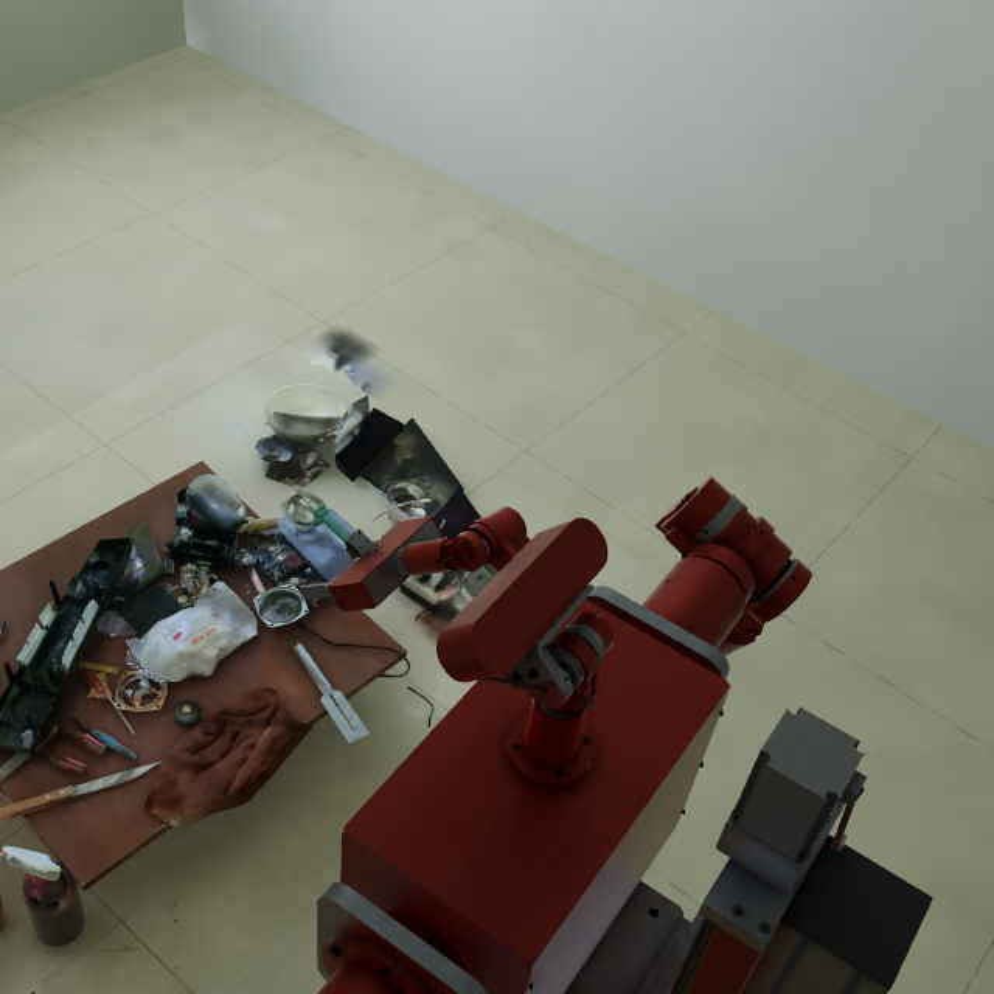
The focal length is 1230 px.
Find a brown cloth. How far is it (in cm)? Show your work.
Location: (244, 755)
Endpoints: (163, 821), (282, 702)
Apparent span = sqrt((282 - 163)^2 + (821 - 702)^2) = 168 px
Physical span ≈ 26.4 cm
Distance = focal length * physical span / apparent span = 1230 * 26.4 / 168 = 193.3 cm
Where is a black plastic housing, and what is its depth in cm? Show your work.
Location: (56, 667)
Endpoints: (34, 627), (85, 652)
Apparent span = sqrt((85 - 34)^2 + (652 - 627)^2) = 57 px
Physical span ≈ 9.7 cm
Distance = focal length * physical span / apparent span = 1230 * 9.7 / 57 = 209.3 cm
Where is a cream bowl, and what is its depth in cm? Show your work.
Location: (302, 424)
Endpoints: (265, 416), (344, 416)
Apparent span = 344 - 265 = 79 px
Physical span ≈ 17.1 cm
Distance = focal length * physical span / apparent span = 1230 * 17.1 / 79 = 266.2 cm
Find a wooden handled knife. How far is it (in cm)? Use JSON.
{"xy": [111, 781], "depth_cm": 189.8}
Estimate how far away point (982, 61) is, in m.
2.506
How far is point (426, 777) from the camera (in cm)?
93.0
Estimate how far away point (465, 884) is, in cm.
87.1
